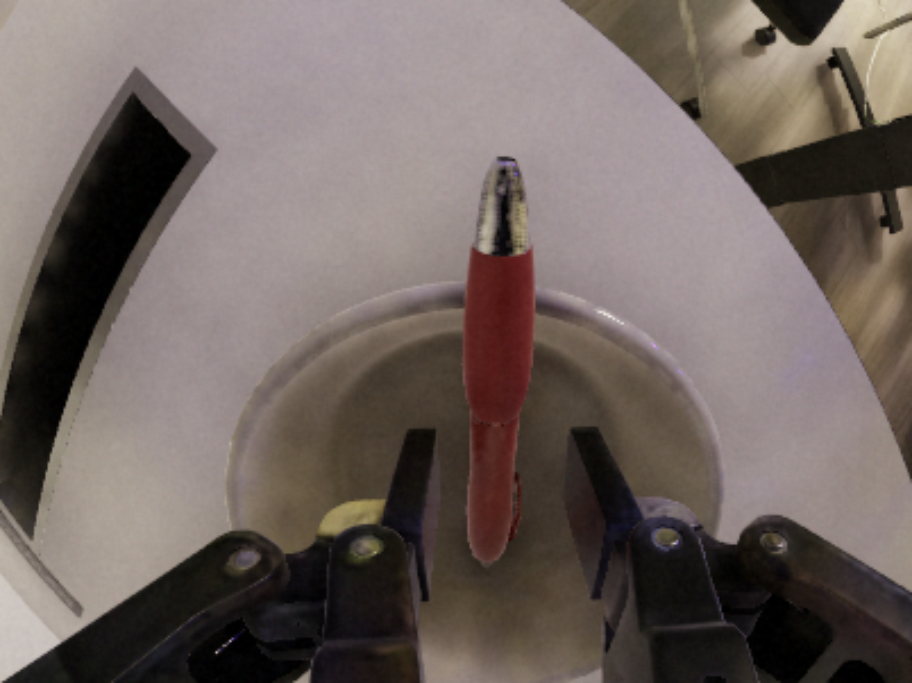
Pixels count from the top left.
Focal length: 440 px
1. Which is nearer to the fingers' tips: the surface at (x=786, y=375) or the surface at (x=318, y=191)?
The surface at (x=318, y=191)
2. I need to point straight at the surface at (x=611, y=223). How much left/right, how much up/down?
Right 40 millimeters; up 56 millimeters
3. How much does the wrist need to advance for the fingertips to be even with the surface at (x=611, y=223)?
54 millimeters
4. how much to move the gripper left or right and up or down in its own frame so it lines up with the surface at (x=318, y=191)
Left 61 millimeters; up 68 millimeters
